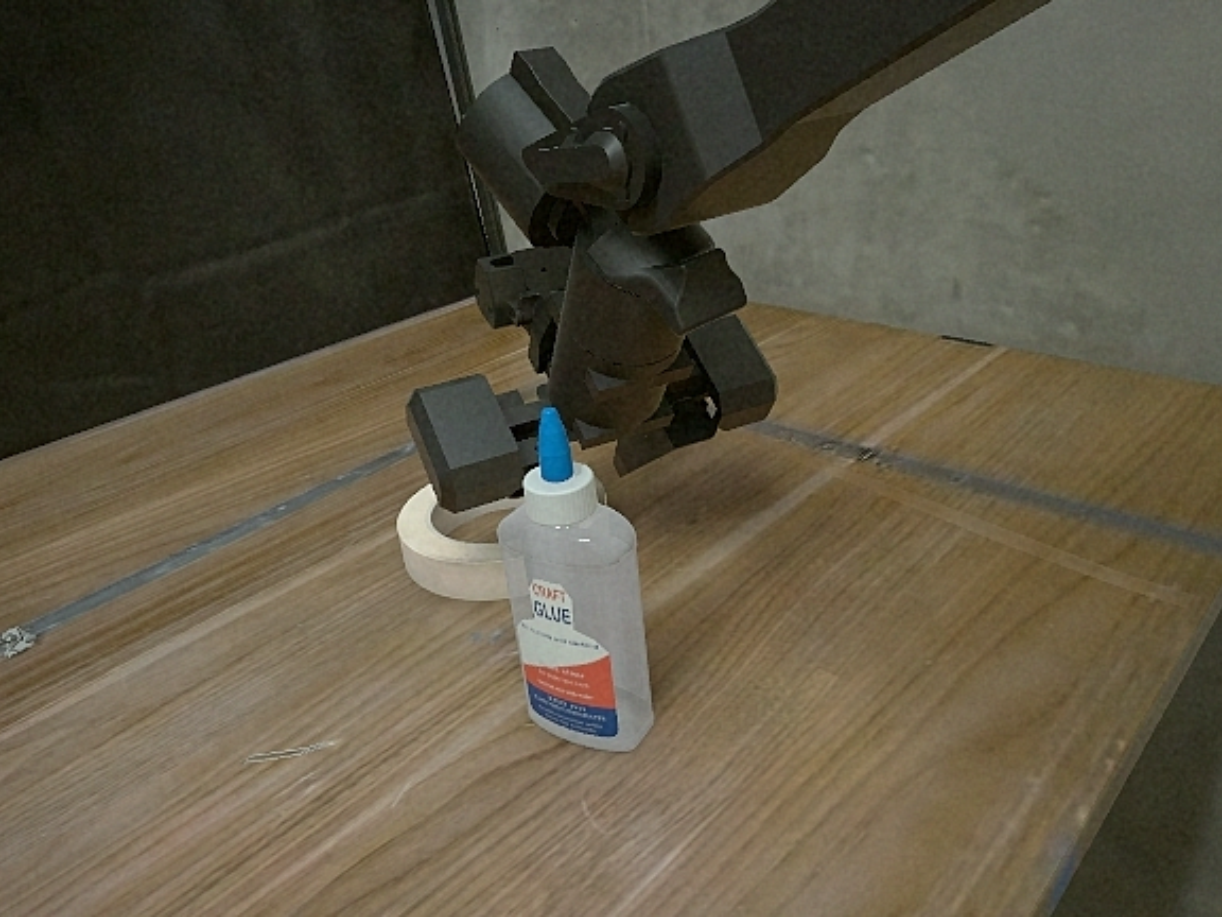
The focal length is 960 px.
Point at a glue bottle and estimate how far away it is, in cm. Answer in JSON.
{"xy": [567, 637], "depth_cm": 37.2}
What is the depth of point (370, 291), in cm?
95.1
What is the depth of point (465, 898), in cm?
33.6
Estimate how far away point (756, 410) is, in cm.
50.8
